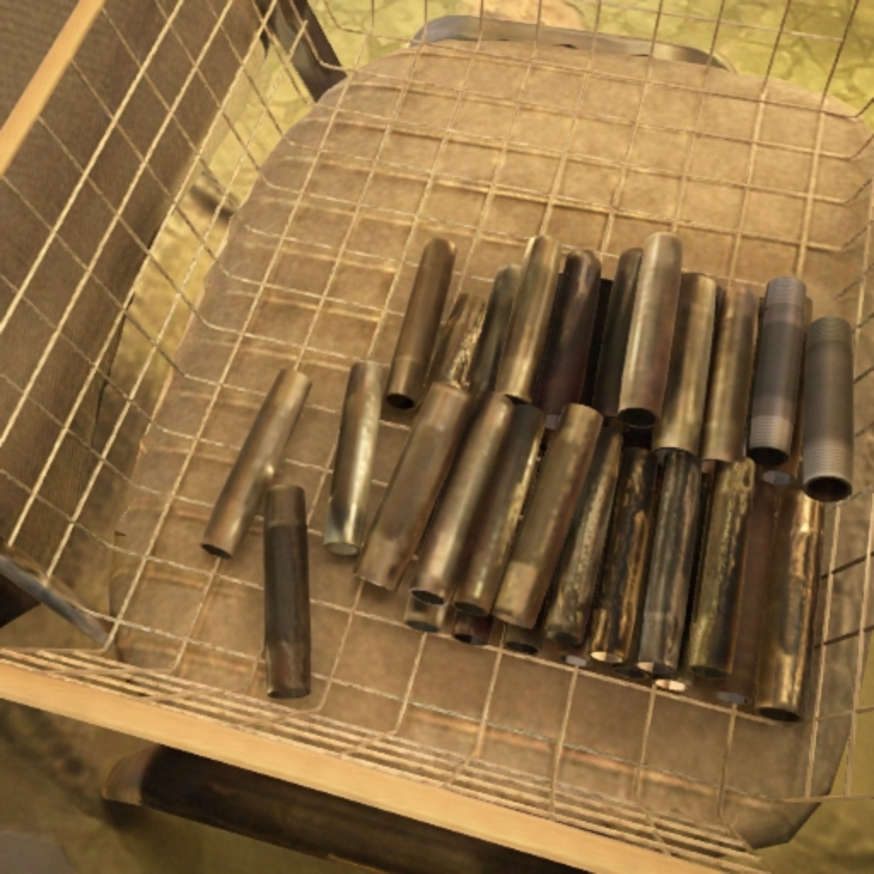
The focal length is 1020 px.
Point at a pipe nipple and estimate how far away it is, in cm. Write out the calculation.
Pixel: (678, 506)
Endpoints: (654, 674), (682, 452)
Span in pixels = sqrt((682 - 654)**2 + (674 - 452)**2) = 224 px
True span ~ 10.4 cm
Distance from the camera = focal length * true span / span in pixels = 1020 * 10.4 / 224 = 47.4 cm
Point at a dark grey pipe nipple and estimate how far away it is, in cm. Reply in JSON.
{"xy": [770, 434], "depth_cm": 48.5}
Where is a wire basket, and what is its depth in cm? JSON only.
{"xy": [514, 828], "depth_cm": 30.2}
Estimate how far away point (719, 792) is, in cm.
44.9
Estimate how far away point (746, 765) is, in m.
0.460
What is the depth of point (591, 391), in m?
0.521
